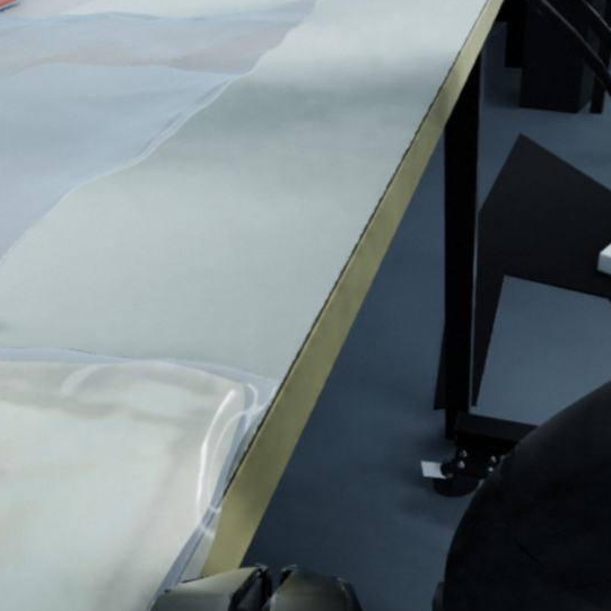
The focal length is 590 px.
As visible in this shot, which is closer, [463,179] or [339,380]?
[463,179]

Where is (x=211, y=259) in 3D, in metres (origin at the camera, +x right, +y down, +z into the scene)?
(-0.027, -0.013, 0.168)

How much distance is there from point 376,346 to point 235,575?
1.23 metres

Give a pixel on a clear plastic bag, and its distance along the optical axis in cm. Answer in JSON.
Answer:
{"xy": [59, 130], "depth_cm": 23.1}

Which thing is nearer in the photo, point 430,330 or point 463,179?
point 463,179

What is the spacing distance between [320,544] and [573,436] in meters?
0.71

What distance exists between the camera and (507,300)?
4.383 ft

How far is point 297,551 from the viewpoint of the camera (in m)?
0.92

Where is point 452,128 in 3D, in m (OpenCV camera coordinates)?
(0.176, -0.212, 0.706)

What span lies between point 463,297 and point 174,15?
1.792 feet

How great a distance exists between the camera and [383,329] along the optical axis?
1322 mm

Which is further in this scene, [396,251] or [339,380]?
[396,251]

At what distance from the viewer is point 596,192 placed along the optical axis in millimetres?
1643

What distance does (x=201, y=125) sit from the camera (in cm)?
25.9

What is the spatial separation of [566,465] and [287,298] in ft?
0.72

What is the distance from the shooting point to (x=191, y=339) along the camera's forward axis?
0.14m

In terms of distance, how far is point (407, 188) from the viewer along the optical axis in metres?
0.21

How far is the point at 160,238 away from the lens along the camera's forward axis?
0.596ft
